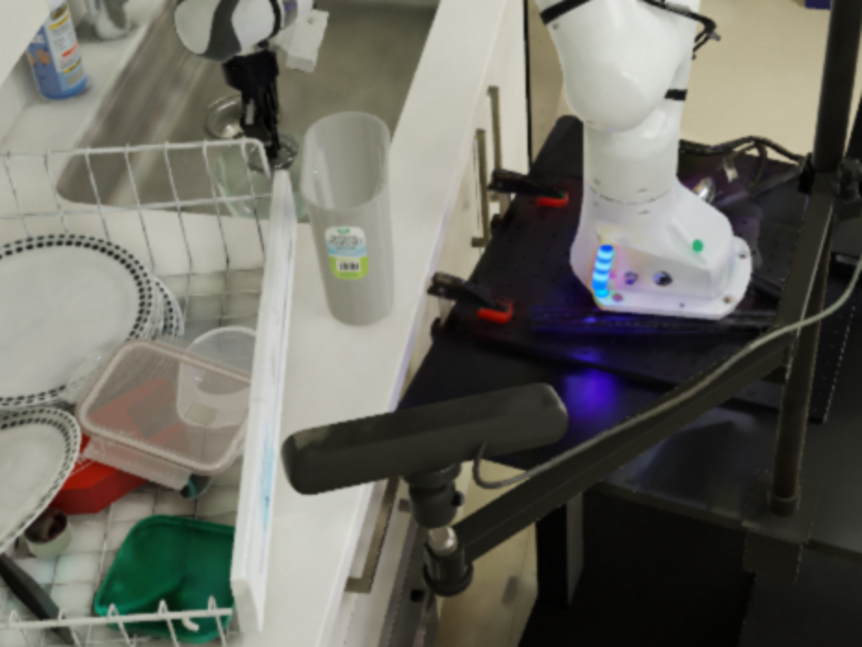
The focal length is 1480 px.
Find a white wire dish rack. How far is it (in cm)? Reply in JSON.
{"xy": [264, 437], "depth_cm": 148.5}
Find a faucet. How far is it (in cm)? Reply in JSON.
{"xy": [106, 13], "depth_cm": 215.0}
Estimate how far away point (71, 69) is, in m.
2.050
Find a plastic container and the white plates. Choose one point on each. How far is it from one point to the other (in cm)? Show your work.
Plastic container: at (346, 203), depth ~ 182.4 cm
White plates: at (32, 450), depth ~ 151.6 cm
Difference across the image ~ 35.5 cm
Depth difference = 182.4 - 151.6 = 30.8 cm
Distance = sqrt(difference across the image**2 + depth difference**2) = sqrt(35.5**2 + 30.8**2) = 47.0 cm
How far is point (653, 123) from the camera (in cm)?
166.7
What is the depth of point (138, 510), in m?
1.558
